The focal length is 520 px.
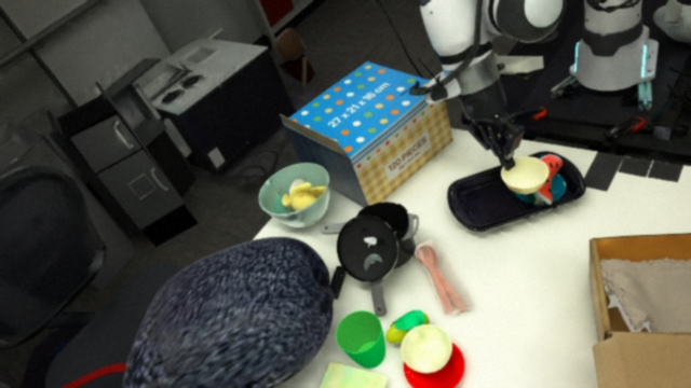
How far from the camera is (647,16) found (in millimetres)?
1409

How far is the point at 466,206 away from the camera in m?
1.066

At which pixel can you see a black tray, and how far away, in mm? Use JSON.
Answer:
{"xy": [478, 206], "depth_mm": 1057}

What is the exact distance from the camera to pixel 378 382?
2.767ft

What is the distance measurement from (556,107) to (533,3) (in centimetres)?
57.7

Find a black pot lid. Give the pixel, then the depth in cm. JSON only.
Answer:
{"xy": [363, 243], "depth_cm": 95.9}

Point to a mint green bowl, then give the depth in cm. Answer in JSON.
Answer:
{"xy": [278, 190], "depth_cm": 120.2}

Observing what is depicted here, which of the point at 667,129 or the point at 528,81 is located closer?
the point at 667,129

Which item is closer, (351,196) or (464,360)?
(464,360)

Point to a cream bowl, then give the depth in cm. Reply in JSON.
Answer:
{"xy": [518, 178], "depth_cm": 98.1}

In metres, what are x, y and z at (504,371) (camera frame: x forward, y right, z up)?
(0.804, 0.247, -0.275)

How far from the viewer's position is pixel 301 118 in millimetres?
1186

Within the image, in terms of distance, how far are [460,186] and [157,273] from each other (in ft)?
3.485

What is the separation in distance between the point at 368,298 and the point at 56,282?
1.063 m

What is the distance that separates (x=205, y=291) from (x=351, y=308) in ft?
0.884

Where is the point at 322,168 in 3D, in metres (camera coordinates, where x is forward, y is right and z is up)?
(1.162, -0.052, 0.057)

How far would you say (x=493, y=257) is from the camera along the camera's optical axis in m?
0.961

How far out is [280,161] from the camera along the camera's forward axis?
8.959 feet

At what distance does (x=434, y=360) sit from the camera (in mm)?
842

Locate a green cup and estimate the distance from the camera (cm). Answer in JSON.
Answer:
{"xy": [364, 335], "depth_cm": 90.0}

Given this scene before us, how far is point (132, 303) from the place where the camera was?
1602 mm

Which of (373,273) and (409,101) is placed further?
(409,101)
